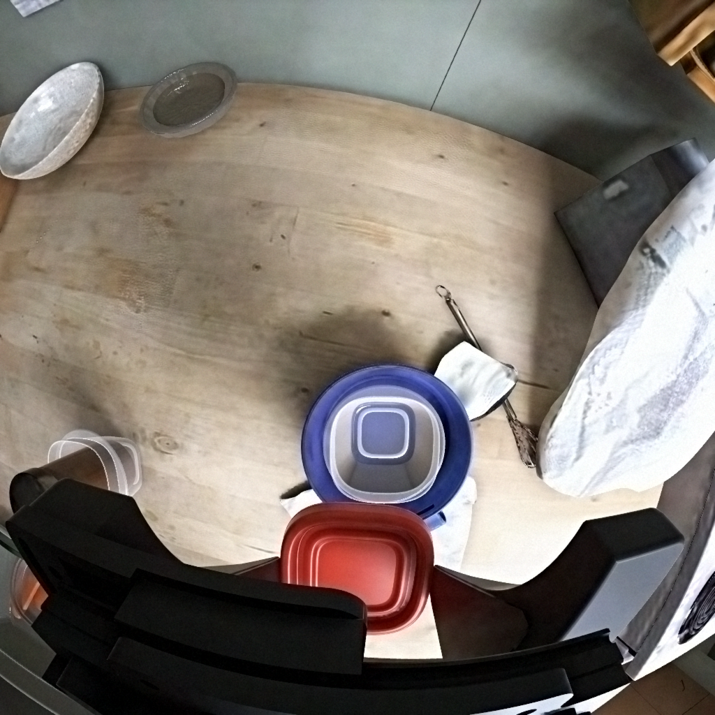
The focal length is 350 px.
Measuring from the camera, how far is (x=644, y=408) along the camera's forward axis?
0.659ft

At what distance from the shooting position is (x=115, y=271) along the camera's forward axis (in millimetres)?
251

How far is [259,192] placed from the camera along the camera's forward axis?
262mm

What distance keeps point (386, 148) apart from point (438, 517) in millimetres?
296

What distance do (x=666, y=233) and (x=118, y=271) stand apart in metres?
0.416

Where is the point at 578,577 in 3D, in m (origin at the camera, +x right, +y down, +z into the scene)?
(0.037, 0.037, 0.043)

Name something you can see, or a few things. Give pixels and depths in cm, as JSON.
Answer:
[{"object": "small round dish", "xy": [170, 96], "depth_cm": 24.7}, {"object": "white bowl", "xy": [54, 118], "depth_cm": 23.2}, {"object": "clear lunchbox", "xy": [361, 438], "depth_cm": 25.6}]

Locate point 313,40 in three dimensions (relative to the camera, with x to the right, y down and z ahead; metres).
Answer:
(-0.038, -0.271, 0.214)

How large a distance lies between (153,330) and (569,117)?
419 mm

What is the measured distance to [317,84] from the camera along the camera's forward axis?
0.274 meters

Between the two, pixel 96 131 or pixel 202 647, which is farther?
pixel 96 131

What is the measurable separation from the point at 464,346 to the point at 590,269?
155 mm

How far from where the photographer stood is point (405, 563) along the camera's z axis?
133mm

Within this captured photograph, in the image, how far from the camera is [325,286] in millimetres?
264

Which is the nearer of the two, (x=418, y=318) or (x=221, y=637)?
(x=221, y=637)

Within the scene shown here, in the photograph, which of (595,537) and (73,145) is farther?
(73,145)

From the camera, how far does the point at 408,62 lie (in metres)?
0.228

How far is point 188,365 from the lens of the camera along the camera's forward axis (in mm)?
255
